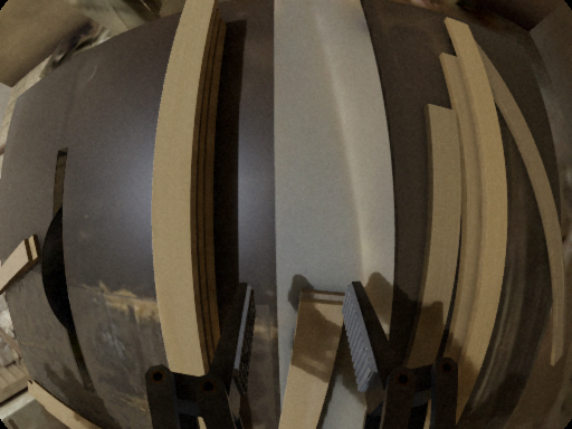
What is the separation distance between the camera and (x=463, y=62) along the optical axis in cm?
17.4

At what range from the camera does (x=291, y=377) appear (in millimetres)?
159

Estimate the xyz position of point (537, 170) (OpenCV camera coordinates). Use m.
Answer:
(0.304, -0.053, 0.174)

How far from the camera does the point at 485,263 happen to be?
170 millimetres

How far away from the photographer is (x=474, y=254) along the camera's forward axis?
17.9cm

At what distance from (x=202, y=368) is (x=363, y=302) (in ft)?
0.441

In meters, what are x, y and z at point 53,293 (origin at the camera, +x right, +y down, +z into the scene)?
(-0.296, 0.100, 0.194)

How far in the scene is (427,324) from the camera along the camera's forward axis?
0.181 metres

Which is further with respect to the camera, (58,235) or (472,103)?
(58,235)

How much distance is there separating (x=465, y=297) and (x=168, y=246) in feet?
0.863

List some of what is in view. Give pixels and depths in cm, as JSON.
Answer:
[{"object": "strip", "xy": [444, 163], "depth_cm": 18.3}]

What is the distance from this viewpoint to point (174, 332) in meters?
0.155

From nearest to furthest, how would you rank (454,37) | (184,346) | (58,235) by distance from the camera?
(184,346) → (454,37) → (58,235)

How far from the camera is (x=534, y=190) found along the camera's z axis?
0.182 metres

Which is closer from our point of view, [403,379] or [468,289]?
[403,379]

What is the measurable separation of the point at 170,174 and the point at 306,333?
14.9 centimetres

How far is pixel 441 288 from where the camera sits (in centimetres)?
18.1

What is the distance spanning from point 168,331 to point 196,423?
0.324 feet
